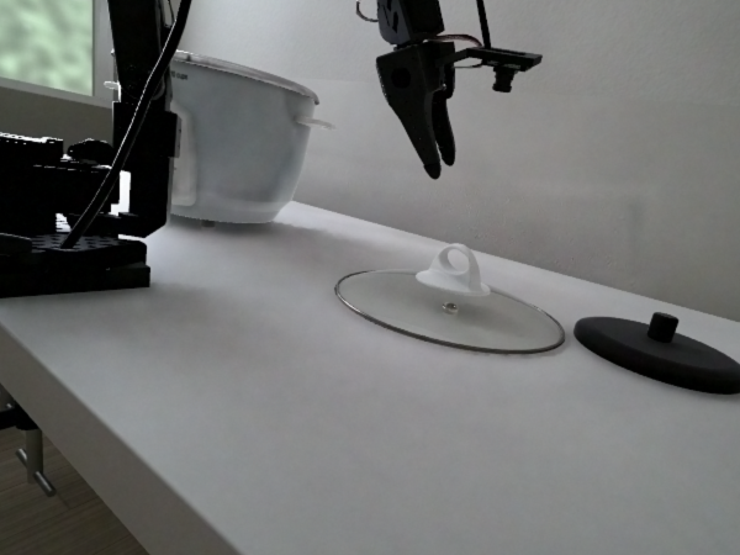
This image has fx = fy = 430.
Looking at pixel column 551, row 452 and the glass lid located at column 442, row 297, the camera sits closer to pixel column 551, row 452.
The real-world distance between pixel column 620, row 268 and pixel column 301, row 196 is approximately 67.9 cm.
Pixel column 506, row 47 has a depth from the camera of 69.4 cm.
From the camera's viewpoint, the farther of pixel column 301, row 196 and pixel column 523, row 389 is pixel column 301, row 196.
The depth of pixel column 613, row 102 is 60.7 cm.
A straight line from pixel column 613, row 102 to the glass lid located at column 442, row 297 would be 49.0 cm long.
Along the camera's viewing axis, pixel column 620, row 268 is 62.0 cm out.
